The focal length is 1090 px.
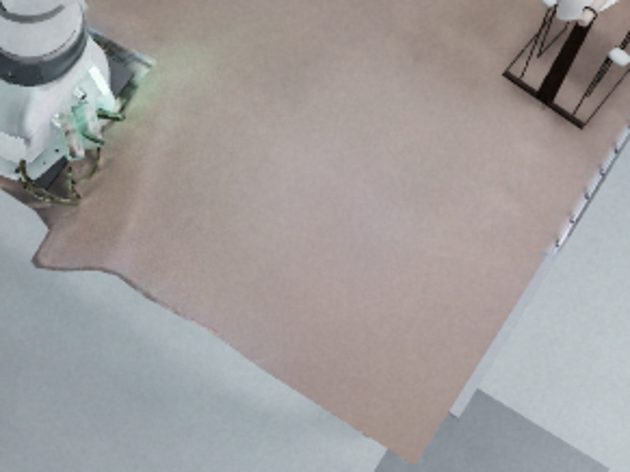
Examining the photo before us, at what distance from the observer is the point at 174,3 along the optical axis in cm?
149.2

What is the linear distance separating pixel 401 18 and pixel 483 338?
45.6 centimetres

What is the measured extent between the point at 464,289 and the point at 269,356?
0.26 m

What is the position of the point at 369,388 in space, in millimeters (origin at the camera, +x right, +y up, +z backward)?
(65, -185, -1313)

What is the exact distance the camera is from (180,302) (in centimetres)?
134.4

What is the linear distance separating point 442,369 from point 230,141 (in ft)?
1.32

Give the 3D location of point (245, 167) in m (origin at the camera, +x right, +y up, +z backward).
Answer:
(-0.090, 0.088, -1.410)

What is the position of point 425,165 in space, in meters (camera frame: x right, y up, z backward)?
(0.142, 0.090, -1.418)

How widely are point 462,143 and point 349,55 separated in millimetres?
194

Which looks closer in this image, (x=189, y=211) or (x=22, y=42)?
(x=22, y=42)

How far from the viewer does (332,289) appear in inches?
53.38

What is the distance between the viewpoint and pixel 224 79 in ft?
4.77

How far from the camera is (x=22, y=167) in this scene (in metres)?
1.36

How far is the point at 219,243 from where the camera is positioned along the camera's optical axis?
1.37 metres

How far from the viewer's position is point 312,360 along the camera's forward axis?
1323 millimetres

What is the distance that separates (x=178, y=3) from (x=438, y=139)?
15.78 inches

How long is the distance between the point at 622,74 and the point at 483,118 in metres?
0.20

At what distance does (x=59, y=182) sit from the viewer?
1.40 m

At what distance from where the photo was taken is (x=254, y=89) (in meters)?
1.45
